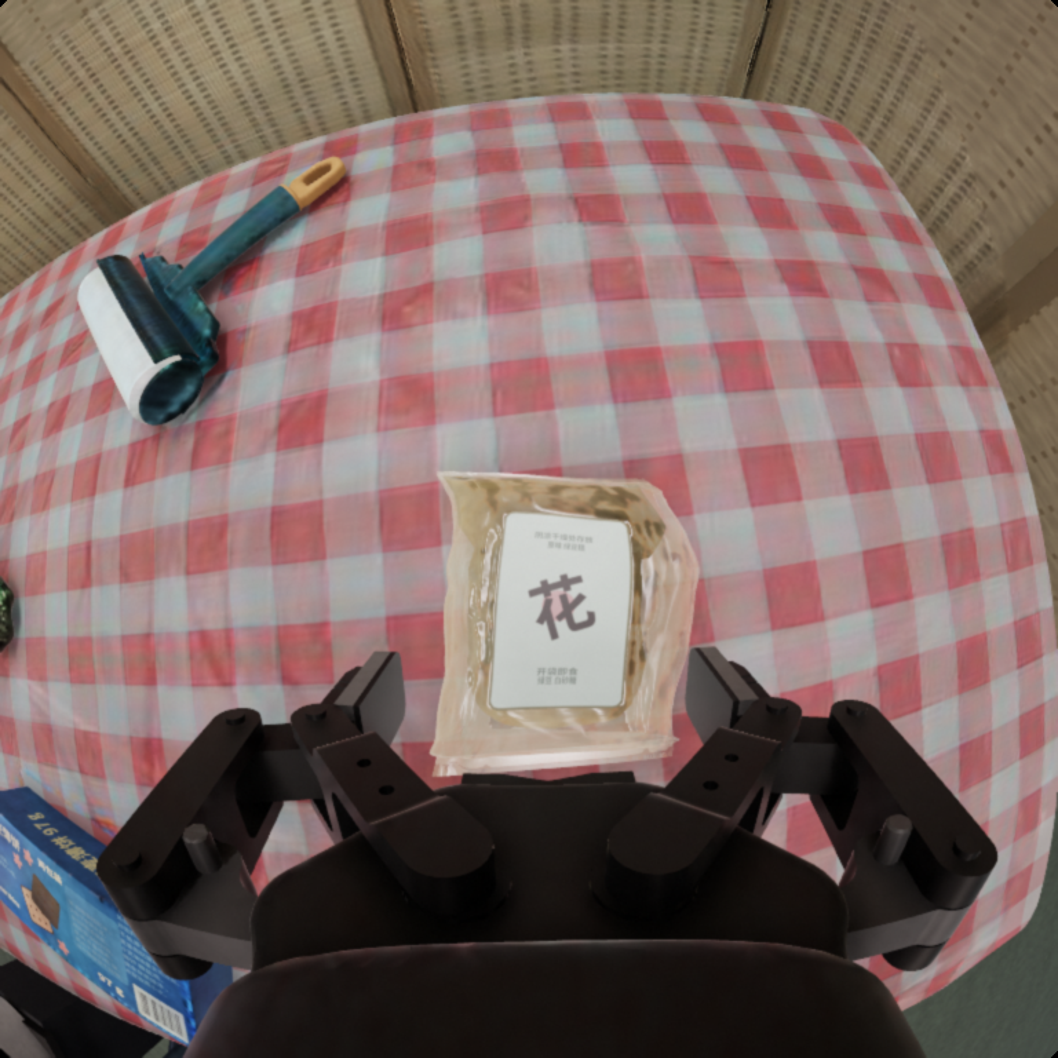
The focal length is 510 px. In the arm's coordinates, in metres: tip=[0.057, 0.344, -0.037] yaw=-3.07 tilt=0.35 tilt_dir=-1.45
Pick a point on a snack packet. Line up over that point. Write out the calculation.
Snack packet: pixel (609, 572)
Spot straight below the gripper: (546, 668)
Offset right in the picture ≈ 0.022 m
Offset up in the picture ≈ 0.032 m
Picture right, in the arm's axes = (cos(yaw), sin(yaw)) = (cos(-3.07), sin(-3.07)) = (-0.997, -0.072)
Picture up, in the arm's axes = (-sin(yaw), cos(yaw)) = (0.072, -0.997)
Move = offset right · picture right + offset up · picture up = 0.022 · (-0.997, -0.072) + 0.032 · (0.072, -0.997) = (-0.020, -0.033) m
New position = tip + move = (0.057, 0.344) + (-0.020, -0.033) = (0.037, 0.311) m
Distance to move = √((-0.020)² + (-0.033)²) = 0.039 m
Lined up before the move (within 0.02 m)? 0.039 ≥ 0.02, so no
